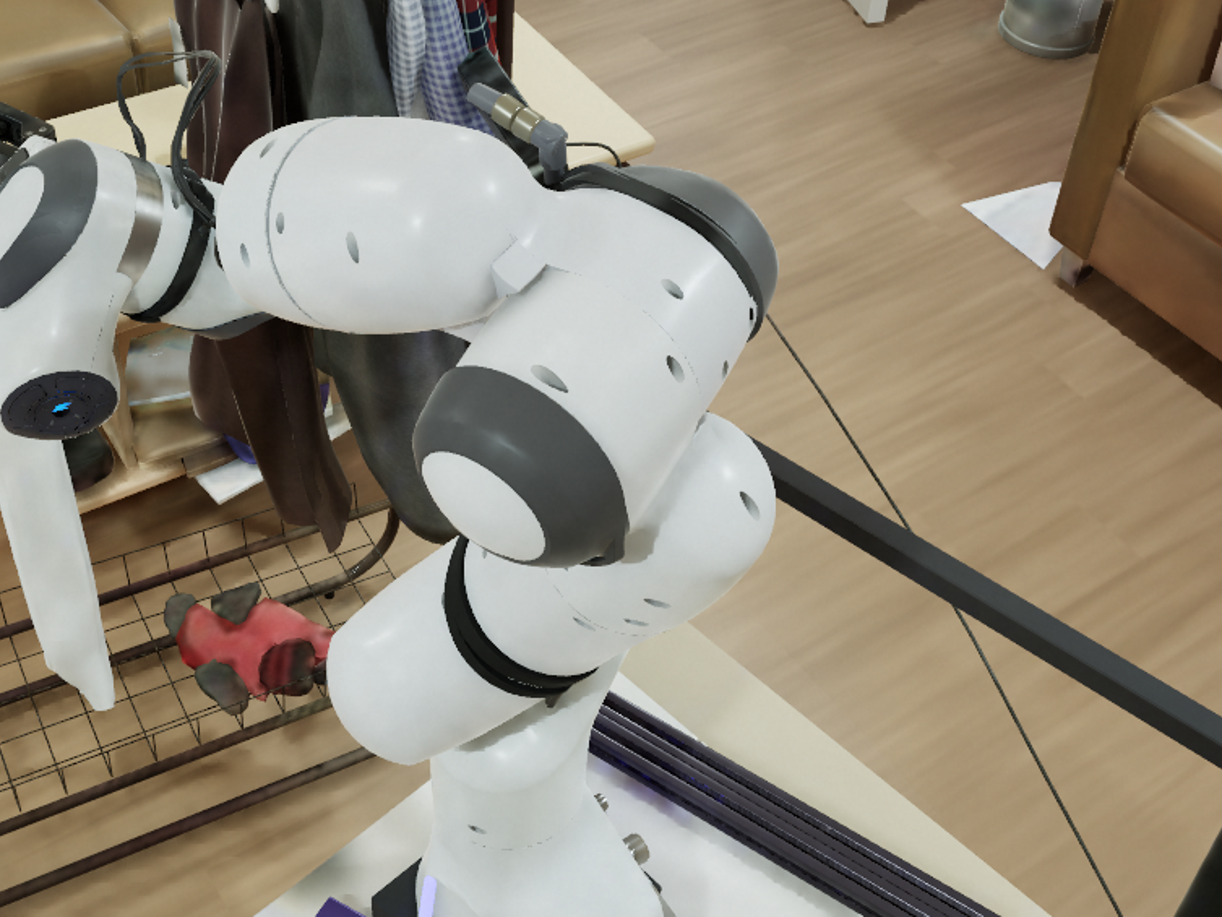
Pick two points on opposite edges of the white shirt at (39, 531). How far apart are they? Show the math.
Real size ≈ 6.0 cm
Edge pixels: (9, 540), (81, 520)
Size in the image = √((81 - 9)² + (540 - 520)²) = 75 px
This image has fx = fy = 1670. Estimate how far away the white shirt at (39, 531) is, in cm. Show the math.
Depth = focal length · real size / size in the image = 1670 · 6.0 / 75 = 133.6 cm
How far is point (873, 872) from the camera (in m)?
1.339
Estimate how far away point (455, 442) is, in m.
0.732
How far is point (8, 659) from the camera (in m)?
2.381
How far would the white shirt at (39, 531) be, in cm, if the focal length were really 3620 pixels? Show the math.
Depth = focal length · real size / size in the image = 3620 · 6.0 / 75 = 289.6 cm
